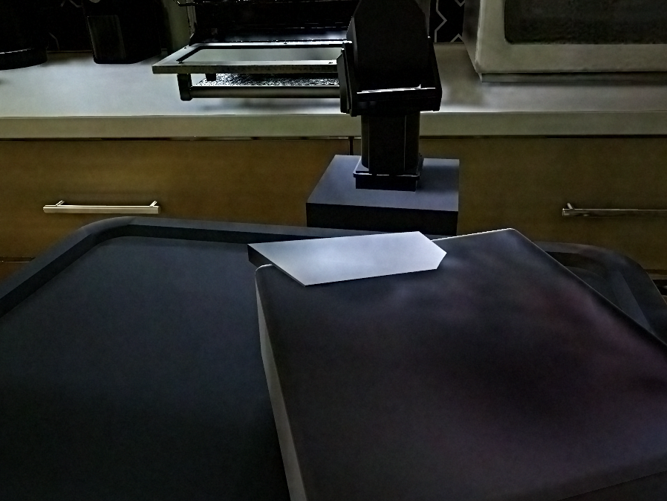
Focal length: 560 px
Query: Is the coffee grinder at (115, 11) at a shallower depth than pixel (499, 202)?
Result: no
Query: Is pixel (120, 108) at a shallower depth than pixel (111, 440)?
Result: no
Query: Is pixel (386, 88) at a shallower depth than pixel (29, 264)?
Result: no
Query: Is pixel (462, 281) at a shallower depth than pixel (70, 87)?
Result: yes
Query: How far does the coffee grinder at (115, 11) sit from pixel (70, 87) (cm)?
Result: 25.8 cm
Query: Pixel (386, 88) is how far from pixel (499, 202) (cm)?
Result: 38.0 cm
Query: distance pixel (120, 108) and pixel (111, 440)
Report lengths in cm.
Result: 76.7 cm
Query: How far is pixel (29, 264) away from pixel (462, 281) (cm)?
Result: 24.9 cm
